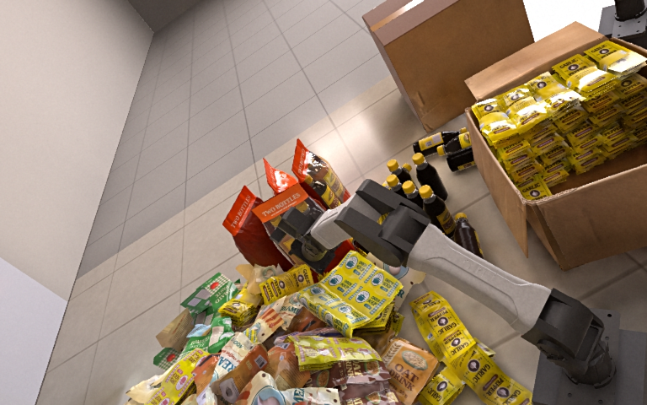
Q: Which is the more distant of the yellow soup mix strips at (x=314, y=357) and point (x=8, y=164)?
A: Of the yellow soup mix strips at (x=314, y=357) and point (x=8, y=164), the one farther from the camera is point (x=8, y=164).
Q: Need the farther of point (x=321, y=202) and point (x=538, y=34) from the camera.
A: When point (x=321, y=202) and point (x=538, y=34) are compared by camera distance, the farther is point (x=538, y=34).
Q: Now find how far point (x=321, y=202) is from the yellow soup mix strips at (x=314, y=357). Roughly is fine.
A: In the real scene, the yellow soup mix strips at (x=314, y=357) and point (x=321, y=202) are separated by 19 in, point to point.
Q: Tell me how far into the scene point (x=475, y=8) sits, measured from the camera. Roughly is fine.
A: The estimated depth of point (x=475, y=8) from the camera is 55 in.
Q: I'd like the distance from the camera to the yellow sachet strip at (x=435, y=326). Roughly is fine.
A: From the viewpoint of this photo, the yellow sachet strip at (x=435, y=326) is 42 in away.
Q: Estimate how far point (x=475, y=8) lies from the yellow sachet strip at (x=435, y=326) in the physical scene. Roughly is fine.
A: The segment joining the yellow sachet strip at (x=435, y=326) and point (x=475, y=8) has a length of 37 in.
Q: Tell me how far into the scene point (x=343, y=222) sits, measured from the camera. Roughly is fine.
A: In this image, the depth of point (x=343, y=222) is roughly 29 in.
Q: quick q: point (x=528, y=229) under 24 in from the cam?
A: nope
